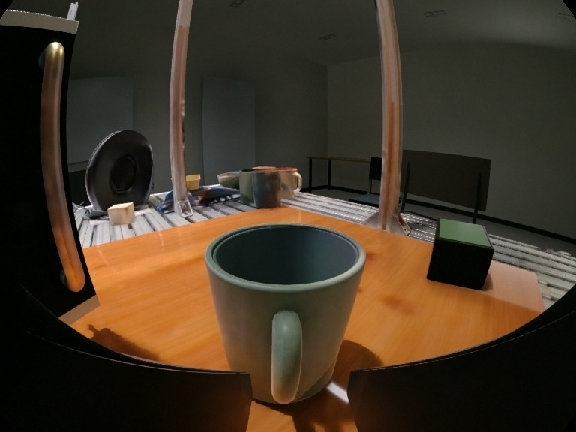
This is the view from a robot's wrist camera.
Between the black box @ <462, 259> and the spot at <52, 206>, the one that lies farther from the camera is the black box @ <462, 259>.
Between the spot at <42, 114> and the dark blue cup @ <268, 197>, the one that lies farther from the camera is the dark blue cup @ <268, 197>.
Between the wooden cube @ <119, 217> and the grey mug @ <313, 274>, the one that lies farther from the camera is the wooden cube.
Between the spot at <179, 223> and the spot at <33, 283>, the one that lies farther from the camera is the spot at <179, 223>.
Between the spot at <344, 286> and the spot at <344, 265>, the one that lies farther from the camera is the spot at <344, 265>.
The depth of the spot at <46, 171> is nine centimetres.
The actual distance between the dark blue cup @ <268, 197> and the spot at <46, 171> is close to fifty-one centimetres.
